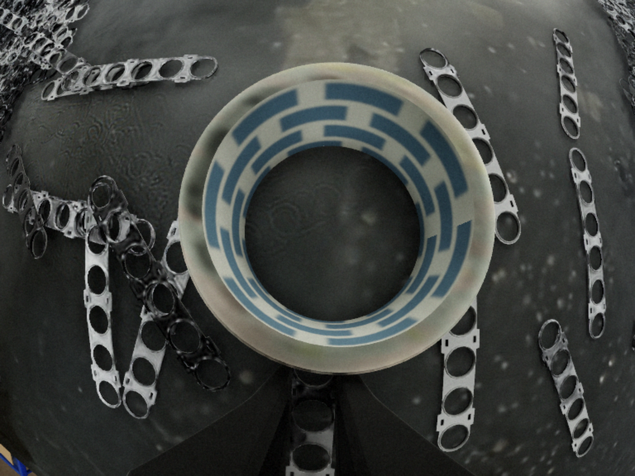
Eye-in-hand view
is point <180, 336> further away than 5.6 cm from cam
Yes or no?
Yes.
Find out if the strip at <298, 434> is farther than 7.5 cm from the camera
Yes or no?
Yes.
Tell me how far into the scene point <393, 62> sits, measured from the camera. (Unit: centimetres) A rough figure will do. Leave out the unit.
14
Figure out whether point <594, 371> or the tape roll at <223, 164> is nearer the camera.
tape roll at <223, 164>
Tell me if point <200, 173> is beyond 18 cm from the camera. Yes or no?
No.
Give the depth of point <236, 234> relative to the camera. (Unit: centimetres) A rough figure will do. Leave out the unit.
12
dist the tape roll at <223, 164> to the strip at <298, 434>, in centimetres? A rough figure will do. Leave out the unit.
10
